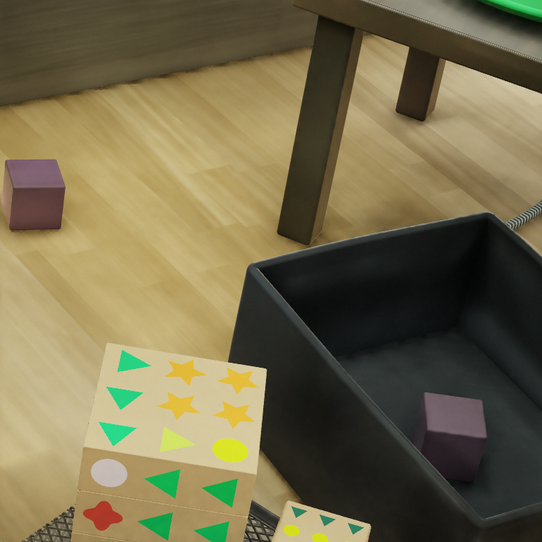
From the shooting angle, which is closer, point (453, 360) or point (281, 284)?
point (281, 284)

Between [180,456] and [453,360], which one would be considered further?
[453,360]

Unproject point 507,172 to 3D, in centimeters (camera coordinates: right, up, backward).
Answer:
(13.1, 5.5, -97.5)

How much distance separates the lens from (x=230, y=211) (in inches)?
35.26

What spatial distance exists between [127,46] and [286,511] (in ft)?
1.484

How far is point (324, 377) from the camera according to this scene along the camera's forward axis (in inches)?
27.13

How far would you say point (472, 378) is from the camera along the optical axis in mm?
791

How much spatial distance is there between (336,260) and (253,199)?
16.5 centimetres

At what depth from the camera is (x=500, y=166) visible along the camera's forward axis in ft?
3.212

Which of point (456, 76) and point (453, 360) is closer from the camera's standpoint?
point (453, 360)

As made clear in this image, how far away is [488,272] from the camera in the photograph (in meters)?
0.798

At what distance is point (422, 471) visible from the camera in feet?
2.118

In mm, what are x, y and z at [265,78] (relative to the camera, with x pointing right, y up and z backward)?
(-3, 112, -1019)

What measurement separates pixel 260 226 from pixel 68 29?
0.159 m

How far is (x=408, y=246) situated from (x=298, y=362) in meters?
0.097

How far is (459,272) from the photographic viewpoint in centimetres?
80.2

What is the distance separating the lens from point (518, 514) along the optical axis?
2.075ft
